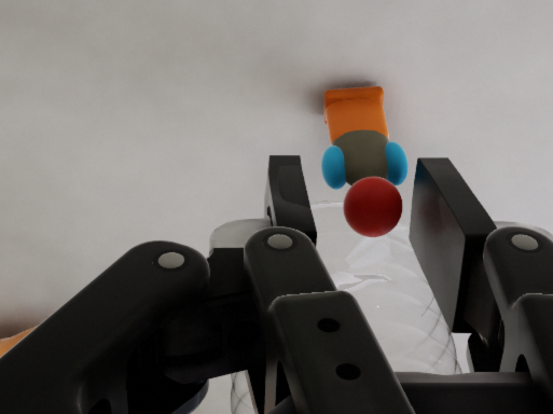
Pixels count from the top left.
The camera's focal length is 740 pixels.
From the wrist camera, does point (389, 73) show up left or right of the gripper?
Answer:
Aligning the TCP with point (389, 73) requires a shift to the right.
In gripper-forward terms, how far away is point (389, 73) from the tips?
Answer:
Point (389, 73) lies ahead of the gripper tips, along the gripper axis, by 2.7 cm.
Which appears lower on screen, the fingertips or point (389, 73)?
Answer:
In the image, the fingertips appear lower than point (389, 73).
